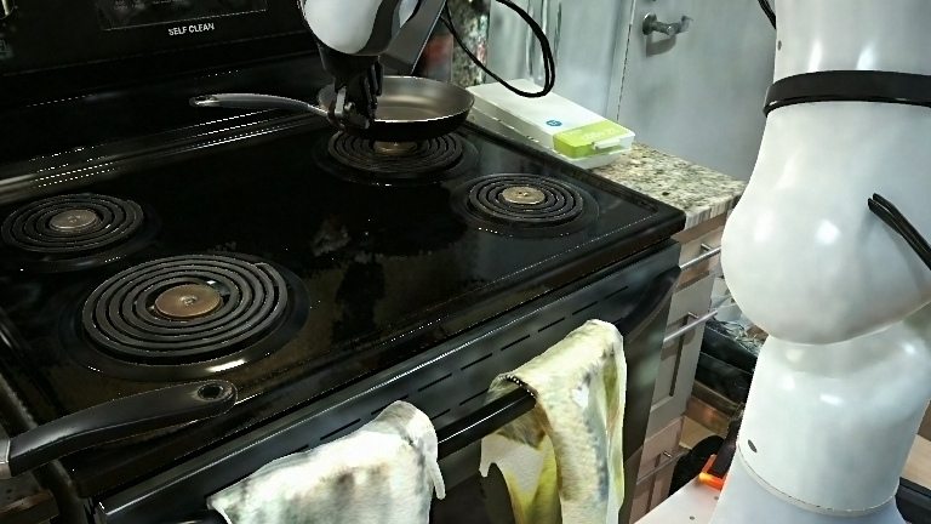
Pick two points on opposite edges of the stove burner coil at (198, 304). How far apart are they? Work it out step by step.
Physical span ≈ 18.9 cm
Edge pixels: (83, 322), (287, 291)
Span in pixels = √((287 − 83)² + (322 − 291)²) = 206 px
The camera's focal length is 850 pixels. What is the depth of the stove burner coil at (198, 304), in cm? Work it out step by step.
Distance from the camera = focal length × physical span ÷ span in pixels = 850 × 18.9 ÷ 206 = 78.0 cm
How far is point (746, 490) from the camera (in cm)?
62.1
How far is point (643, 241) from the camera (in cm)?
103.6
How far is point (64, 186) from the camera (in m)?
1.088
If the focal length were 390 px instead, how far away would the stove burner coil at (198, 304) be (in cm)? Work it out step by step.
Distance from the camera = focal length × physical span ÷ span in pixels = 390 × 18.9 ÷ 206 = 35.8 cm
